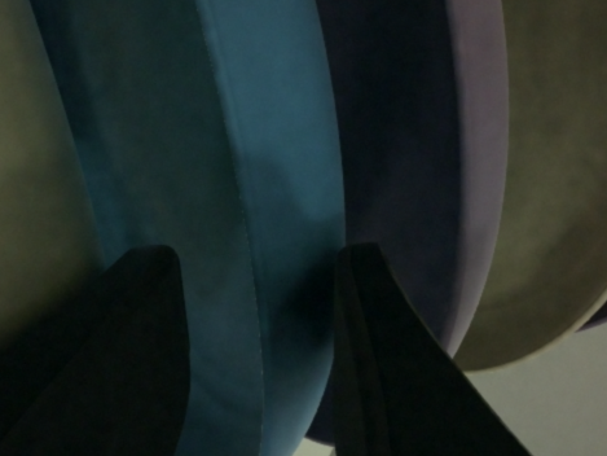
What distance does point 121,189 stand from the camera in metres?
0.216

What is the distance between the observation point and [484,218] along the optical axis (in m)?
0.082

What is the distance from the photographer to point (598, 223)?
0.449 ft

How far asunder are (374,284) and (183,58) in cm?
8.9

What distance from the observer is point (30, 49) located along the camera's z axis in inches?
2.63

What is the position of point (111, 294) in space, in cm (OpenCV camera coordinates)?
(-2.0, 0.7, 6.2)

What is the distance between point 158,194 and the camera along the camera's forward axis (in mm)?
180

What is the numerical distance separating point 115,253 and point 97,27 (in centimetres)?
8.3

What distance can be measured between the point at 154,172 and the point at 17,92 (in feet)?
0.377

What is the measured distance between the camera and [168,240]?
0.186 m

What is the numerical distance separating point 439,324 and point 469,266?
4.0cm

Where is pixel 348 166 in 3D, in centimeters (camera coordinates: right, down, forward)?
(1.1, -1.5, 14.5)

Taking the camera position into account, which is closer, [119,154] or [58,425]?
[58,425]

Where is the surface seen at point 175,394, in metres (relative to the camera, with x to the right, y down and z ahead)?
(-0.016, 0.021, 0.076)

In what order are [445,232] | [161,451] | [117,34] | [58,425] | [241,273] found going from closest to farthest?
1. [58,425]
2. [161,451]
3. [445,232]
4. [241,273]
5. [117,34]

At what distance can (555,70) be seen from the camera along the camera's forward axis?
0.139m

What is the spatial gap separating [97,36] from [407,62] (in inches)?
4.29

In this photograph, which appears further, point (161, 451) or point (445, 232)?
point (445, 232)

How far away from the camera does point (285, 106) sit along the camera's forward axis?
0.065 metres

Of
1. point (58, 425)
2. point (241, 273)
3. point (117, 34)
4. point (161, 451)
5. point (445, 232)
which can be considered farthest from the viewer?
point (117, 34)

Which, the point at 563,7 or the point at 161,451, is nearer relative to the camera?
the point at 161,451

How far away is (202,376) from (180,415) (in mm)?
105

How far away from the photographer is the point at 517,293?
165mm
